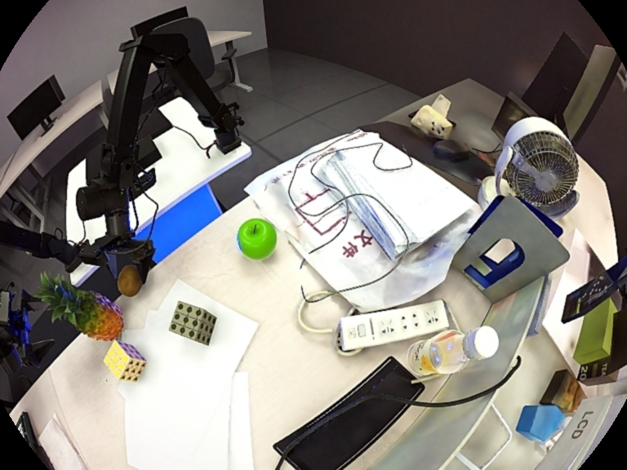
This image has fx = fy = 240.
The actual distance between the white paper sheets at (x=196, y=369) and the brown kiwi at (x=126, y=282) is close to 23.0 centimeters.
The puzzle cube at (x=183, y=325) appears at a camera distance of 35.2 centimeters.
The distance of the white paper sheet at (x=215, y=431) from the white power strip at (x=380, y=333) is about 33.6 centimeters.
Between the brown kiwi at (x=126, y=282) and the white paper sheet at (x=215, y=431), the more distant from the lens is the brown kiwi.
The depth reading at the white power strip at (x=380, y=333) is 36.4 centimeters.
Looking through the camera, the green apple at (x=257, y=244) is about 42.7 centimeters away.
